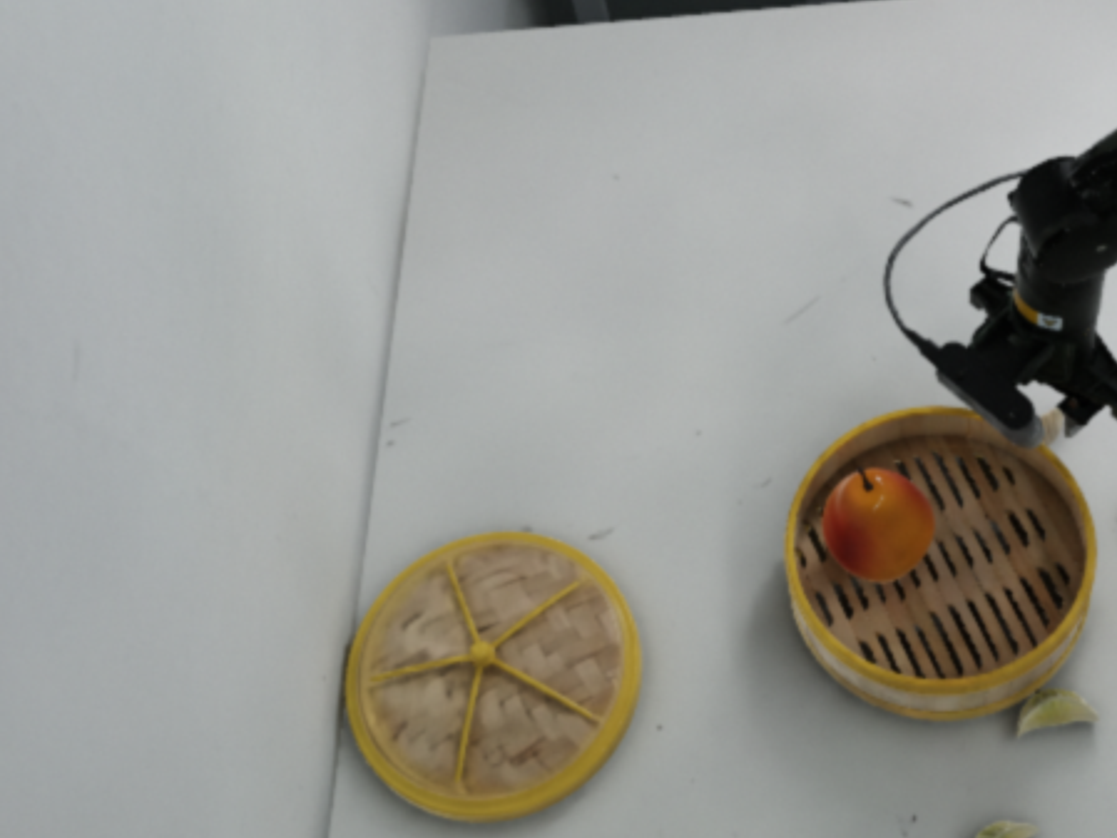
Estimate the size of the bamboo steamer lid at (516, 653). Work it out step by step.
Actual size ≈ 21.7 cm
Edge pixels: (388, 783), (601, 569)
Size in pixels = √((601 − 388)² + (783 − 569)²) = 302 px
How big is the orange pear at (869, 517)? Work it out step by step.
Actual size ≈ 7.8 cm
Edge pixels: (837, 485), (916, 564)
Size in pixels = √((916 − 837)² + (564 − 485)²) = 112 px
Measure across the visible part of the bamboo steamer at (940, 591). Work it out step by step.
Actual size ≈ 22.9 cm
Edge pixels: (940, 405), (940, 721)
Size in pixels = 721 − 405 = 316 px
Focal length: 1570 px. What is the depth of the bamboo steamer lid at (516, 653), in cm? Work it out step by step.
Depth = focal length × actual size / size in pixels = 1570 × 21.7 / 302 = 112.8 cm
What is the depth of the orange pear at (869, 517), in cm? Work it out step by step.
Depth = focal length × actual size / size in pixels = 1570 × 7.8 / 112 = 109.3 cm
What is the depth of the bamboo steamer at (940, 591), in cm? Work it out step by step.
Depth = focal length × actual size / size in pixels = 1570 × 22.9 / 316 = 113.8 cm
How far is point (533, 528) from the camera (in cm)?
122.4
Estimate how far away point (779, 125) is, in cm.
139.0
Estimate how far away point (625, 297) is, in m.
1.32
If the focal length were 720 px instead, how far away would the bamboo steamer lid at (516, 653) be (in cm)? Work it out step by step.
Depth = focal length × actual size / size in pixels = 720 × 21.7 / 302 = 51.7 cm
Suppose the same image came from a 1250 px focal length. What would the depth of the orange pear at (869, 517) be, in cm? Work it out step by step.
Depth = focal length × actual size / size in pixels = 1250 × 7.8 / 112 = 87.1 cm
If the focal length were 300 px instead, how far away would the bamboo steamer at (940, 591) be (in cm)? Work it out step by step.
Depth = focal length × actual size / size in pixels = 300 × 22.9 / 316 = 21.7 cm
